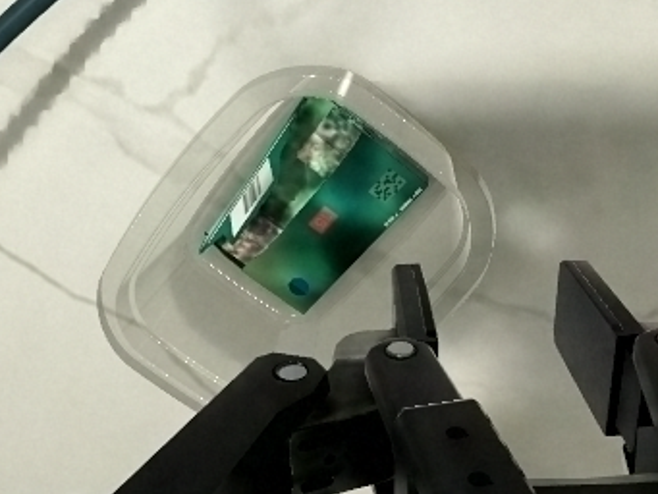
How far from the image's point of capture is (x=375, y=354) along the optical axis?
122 millimetres

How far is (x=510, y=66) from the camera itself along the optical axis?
0.292 m

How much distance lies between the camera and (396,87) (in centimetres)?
30.4

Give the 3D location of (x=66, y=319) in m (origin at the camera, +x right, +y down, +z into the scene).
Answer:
(-0.134, 0.036, 0.391)

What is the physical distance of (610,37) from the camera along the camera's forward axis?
0.921ft

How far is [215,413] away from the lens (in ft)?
0.355

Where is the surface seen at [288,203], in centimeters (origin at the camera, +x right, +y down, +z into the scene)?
(-1.7, -2.0, 33.4)

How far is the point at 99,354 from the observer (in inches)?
15.69

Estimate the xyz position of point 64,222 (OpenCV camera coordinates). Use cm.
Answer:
(-12.6, -1.2, 36.2)

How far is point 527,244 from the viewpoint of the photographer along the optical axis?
12.98 inches

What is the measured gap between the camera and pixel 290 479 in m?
0.119

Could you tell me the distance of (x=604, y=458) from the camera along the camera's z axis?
0.382 metres
